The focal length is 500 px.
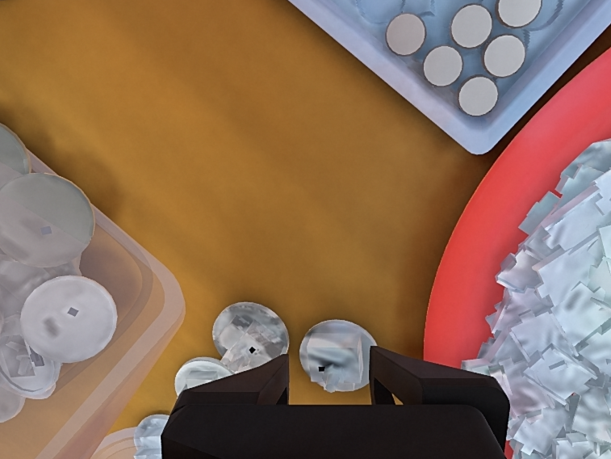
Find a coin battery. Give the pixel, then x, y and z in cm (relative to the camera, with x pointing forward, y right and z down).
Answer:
[408, 39], at (13.7, 2.8, -5.1)

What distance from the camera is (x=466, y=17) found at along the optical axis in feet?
0.433

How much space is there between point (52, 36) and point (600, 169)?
0.612 ft

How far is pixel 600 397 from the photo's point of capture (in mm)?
154

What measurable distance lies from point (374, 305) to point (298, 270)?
0.107 ft

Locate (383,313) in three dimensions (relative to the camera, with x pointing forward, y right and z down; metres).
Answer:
(0.190, 0.030, 0.032)

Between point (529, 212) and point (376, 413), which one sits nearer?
point (376, 413)

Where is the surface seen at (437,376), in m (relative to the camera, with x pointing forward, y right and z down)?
(0.115, 0.031, 0.035)

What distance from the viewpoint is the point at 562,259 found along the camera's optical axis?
144mm

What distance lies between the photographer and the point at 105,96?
0.606 feet

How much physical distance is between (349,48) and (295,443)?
10.2 centimetres

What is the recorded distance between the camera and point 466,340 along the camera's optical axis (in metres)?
0.167

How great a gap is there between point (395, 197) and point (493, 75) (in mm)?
53

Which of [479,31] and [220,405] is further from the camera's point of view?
[479,31]

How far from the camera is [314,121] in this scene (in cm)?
17.1

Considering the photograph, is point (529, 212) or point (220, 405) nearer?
point (220, 405)

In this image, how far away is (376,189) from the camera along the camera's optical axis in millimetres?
175

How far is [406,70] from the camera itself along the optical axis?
140mm
